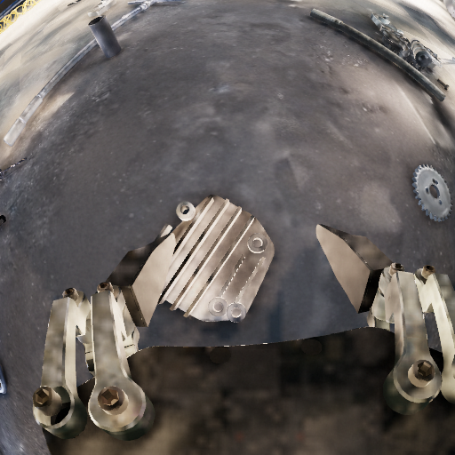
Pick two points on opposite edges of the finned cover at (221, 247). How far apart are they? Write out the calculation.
Actual size ≈ 8.5 cm
Endpoints: (207, 321), (231, 202)
Size in pixels = sqrt((231 - 207)^2 + (321 - 202)^2) = 121 px
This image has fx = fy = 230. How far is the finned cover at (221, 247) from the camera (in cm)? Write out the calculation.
Depth = focal length * actual size / size in pixels = 230 * 8.5 / 121 = 16.2 cm
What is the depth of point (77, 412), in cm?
2.5
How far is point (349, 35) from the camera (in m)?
0.24
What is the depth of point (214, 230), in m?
0.16
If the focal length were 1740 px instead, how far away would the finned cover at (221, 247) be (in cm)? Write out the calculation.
Depth = focal length * actual size / size in pixels = 1740 * 8.5 / 121 = 122.2 cm
